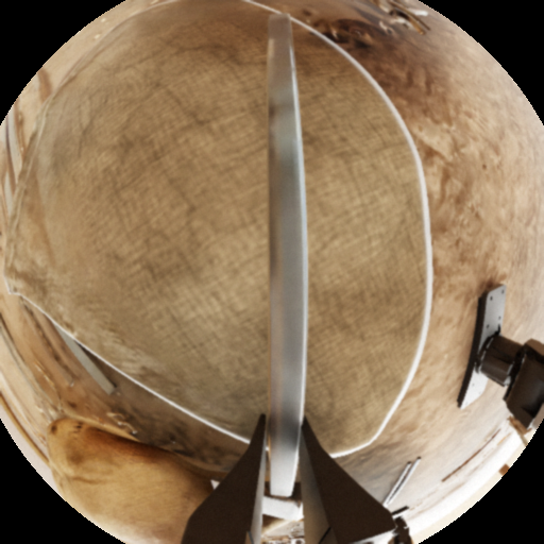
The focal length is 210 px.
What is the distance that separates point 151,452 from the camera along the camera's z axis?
17.6 cm

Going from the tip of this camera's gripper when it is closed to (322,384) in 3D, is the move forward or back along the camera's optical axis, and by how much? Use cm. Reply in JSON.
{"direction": "forward", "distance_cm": 6.8}

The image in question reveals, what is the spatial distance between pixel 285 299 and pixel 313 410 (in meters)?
0.152

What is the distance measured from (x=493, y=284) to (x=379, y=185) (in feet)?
0.829

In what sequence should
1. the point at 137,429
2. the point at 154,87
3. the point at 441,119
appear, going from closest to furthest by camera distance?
the point at 154,87 → the point at 441,119 → the point at 137,429

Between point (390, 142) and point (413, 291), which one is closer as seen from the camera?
point (390, 142)

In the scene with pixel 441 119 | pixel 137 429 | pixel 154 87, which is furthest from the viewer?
pixel 137 429

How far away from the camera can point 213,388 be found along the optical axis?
164 mm

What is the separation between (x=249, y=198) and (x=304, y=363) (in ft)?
0.357

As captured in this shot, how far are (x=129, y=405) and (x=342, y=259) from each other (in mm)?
282

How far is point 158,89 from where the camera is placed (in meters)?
0.121

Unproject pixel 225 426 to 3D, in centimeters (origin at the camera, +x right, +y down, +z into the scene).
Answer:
(-4.5, 15.2, 16.7)

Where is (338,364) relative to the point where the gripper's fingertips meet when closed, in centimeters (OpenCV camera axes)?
(5.1, -0.3, 6.7)

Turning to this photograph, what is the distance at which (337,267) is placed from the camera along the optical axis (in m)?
0.156

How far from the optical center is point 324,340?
0.164 meters

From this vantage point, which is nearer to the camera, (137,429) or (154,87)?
(154,87)

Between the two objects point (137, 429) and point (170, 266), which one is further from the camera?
point (137, 429)

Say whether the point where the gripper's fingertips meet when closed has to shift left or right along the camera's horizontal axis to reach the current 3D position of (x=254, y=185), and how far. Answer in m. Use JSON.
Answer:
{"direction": "left", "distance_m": 0.019}

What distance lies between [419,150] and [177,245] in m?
0.245

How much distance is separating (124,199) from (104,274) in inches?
2.52

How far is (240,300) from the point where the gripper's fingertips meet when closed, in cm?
8.8

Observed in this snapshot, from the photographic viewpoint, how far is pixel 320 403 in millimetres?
170

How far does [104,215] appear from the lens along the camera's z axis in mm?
133

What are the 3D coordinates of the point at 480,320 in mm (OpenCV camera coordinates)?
(276, 64, 179)

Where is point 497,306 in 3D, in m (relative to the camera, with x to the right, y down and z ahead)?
(0.314, 0.048, 0.173)

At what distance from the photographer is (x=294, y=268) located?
0.085m

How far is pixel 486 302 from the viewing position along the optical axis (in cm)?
17.0
